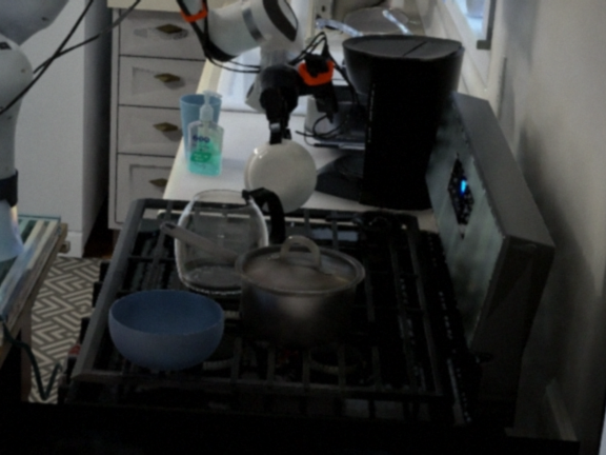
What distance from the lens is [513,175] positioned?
2.222 m

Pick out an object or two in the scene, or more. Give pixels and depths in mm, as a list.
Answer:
- blue bowl (173, 329): 2146 mm
- black stove (120, 378): 2020 mm
- steel saucepan (308, 314): 2115 mm

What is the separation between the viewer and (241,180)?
2959mm

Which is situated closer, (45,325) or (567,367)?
(567,367)

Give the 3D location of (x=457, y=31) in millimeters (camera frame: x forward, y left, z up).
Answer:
(3796, -403, 513)

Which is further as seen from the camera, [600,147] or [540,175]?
[540,175]

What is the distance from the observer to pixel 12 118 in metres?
2.396

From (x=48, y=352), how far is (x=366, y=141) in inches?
67.22

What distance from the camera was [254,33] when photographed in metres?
2.758

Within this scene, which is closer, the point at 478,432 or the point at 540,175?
the point at 478,432

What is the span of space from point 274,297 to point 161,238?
1.548ft

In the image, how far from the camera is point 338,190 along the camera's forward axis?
2.886 meters

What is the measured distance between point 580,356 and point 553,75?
1.786 ft

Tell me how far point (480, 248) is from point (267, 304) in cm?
32.0

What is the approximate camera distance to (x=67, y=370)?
88.42 inches

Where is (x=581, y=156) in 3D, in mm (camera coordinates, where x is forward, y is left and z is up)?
(2061, -394, 101)

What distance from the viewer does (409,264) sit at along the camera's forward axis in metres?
2.616

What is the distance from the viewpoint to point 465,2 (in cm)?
346.7
